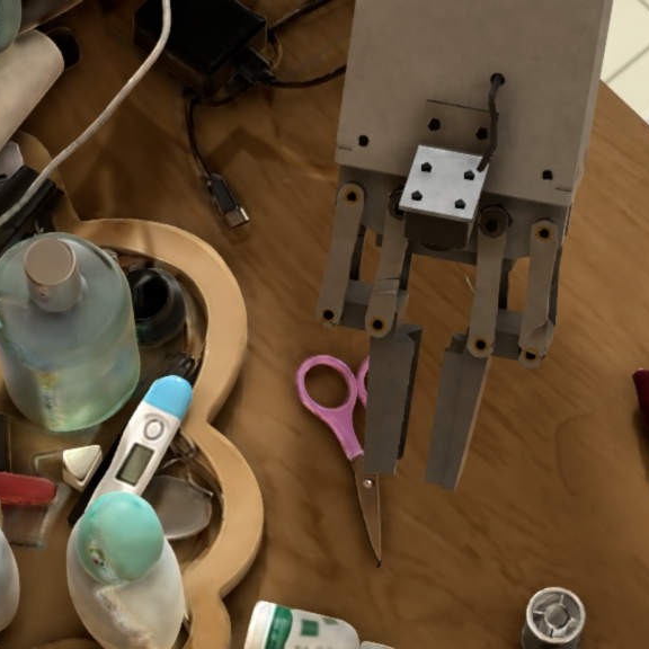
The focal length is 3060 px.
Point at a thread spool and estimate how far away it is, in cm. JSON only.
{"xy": [556, 609], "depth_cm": 126.5}
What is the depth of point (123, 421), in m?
1.32
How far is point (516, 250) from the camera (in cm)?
114.5
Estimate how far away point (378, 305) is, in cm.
116.0
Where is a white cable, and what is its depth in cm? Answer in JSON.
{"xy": [62, 156], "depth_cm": 131.3}
